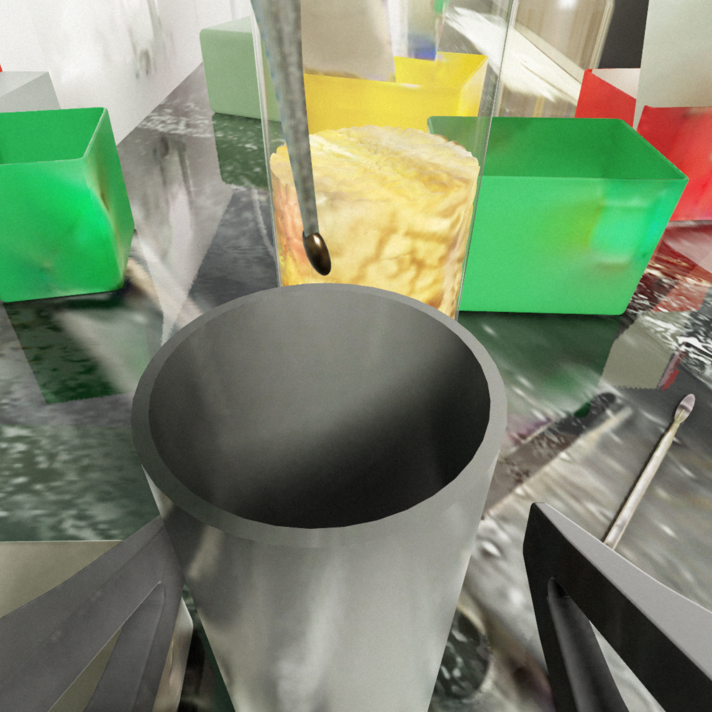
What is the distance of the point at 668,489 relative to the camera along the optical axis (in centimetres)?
23.7

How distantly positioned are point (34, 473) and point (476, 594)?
0.199 metres

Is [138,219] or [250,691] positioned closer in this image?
[250,691]

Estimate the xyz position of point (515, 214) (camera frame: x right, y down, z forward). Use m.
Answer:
(0.087, -0.077, 0.293)

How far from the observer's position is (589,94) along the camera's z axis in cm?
45.7

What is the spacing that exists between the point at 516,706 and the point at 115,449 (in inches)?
7.74

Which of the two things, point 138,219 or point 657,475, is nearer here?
point 657,475

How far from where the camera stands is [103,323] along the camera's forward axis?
32.6cm

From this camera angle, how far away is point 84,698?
126mm

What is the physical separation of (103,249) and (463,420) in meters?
0.316

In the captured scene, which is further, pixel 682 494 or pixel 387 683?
pixel 682 494

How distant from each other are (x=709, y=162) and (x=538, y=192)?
21.7 cm

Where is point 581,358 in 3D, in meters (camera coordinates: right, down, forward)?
(0.129, 0.002, 0.306)

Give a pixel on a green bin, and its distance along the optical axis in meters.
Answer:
[18, 201], 0.301 meters

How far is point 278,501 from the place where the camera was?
11.4 centimetres

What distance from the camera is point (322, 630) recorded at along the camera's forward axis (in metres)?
0.061

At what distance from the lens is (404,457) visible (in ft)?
0.331

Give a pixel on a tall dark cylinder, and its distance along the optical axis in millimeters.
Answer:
[318, 471], 112 millimeters

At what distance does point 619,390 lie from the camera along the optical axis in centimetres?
28.6
